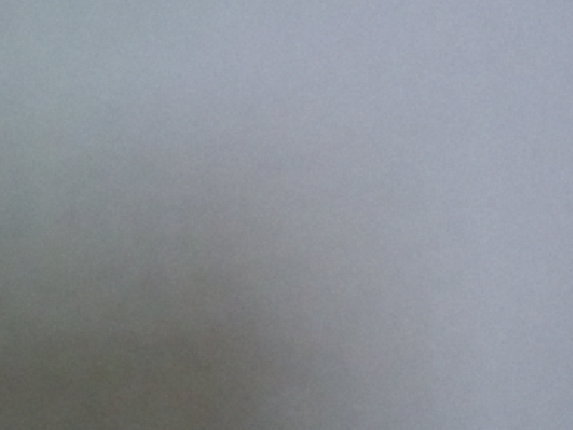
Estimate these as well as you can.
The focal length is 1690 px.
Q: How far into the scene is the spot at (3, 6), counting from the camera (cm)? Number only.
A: 17.5
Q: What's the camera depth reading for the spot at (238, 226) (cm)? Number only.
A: 16.1
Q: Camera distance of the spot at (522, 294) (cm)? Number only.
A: 14.9
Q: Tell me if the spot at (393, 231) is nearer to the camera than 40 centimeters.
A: Yes.
